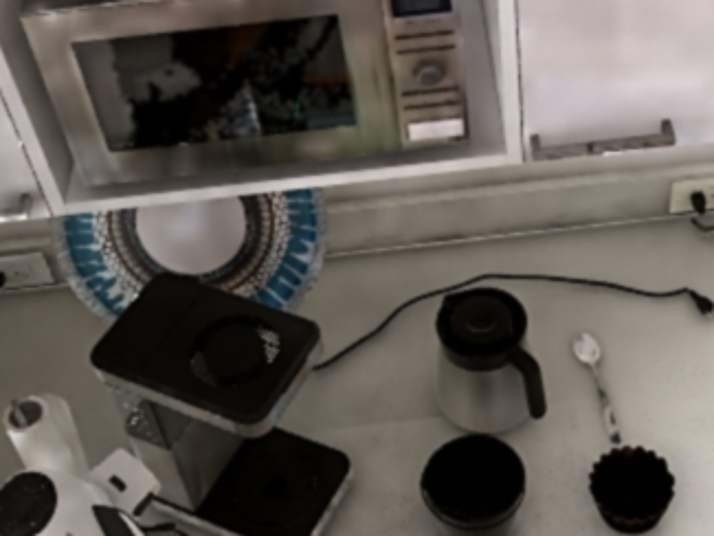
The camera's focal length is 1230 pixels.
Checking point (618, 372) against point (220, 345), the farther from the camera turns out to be point (618, 372).
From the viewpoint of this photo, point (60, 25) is 1.4 metres away.
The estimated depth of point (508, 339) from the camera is 1.8 metres.
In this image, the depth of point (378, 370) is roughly 2.0 metres.
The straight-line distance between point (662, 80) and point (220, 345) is 0.6 metres.
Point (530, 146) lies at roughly 1.5 metres from the camera.
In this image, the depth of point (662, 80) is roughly 1.4 metres.
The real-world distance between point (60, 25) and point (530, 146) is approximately 0.6 metres.
